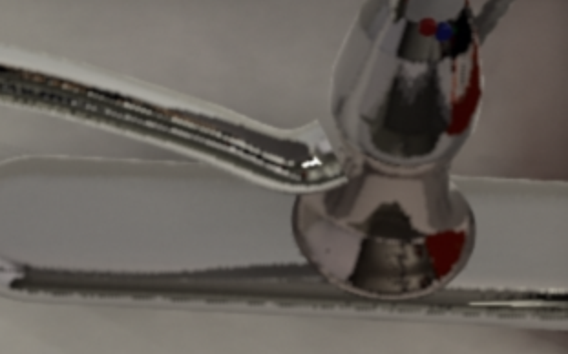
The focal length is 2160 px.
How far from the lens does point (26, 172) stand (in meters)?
0.705

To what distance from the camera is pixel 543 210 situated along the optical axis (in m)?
0.712

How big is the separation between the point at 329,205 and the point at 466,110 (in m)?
0.065

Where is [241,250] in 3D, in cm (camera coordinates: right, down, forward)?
(-1.3, 2.4, 68.9)

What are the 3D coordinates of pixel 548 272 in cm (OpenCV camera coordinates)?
(8.4, 3.0, 69.4)

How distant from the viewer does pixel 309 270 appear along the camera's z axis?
686 millimetres

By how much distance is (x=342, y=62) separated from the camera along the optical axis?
64.4 centimetres

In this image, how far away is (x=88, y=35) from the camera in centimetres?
76.8

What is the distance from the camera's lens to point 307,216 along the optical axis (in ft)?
2.270

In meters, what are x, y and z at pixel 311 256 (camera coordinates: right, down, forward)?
(0.009, 0.025, 0.686)

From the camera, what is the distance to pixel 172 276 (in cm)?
68.1

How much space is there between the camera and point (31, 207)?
694mm

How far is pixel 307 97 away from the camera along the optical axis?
755 millimetres

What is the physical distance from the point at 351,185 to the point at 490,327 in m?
0.066
